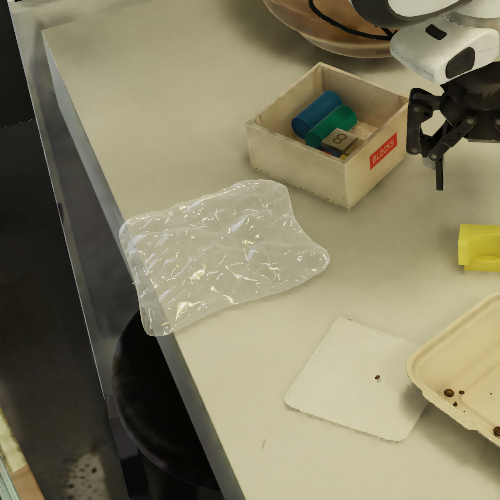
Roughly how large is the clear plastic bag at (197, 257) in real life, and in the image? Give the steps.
Real size ≈ 17.6 cm
Edges: (134, 281), (295, 220)
Apparent size = √((295 - 134)² + (281 - 220)²) = 172 px
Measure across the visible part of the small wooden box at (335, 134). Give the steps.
Real size ≈ 15.5 cm
Edges: (267, 105), (398, 162)
Apparent size = √((398 - 267)² + (162 - 105)²) = 143 px
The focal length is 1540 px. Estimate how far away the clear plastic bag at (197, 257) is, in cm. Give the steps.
Distance from the camera = focal length × real size / apparent size = 1540 × 17.6 / 172 = 157.6 cm
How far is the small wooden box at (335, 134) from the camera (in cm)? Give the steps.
Distance from the camera = focal length × real size / apparent size = 1540 × 15.5 / 143 = 166.9 cm
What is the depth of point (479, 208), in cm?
161.7
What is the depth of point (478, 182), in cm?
164.9
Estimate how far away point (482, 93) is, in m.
1.357
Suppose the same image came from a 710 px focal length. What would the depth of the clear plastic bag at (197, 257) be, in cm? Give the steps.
Distance from the camera = focal length × real size / apparent size = 710 × 17.6 / 172 = 72.7 cm
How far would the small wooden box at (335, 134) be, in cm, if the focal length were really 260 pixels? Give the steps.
Distance from the camera = focal length × real size / apparent size = 260 × 15.5 / 143 = 28.2 cm
